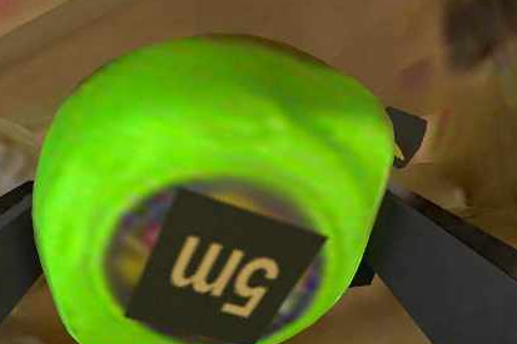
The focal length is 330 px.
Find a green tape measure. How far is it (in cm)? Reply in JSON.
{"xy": [178, 136], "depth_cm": 5.0}
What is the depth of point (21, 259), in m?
0.06
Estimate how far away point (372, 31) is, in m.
0.07
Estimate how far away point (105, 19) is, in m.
0.07
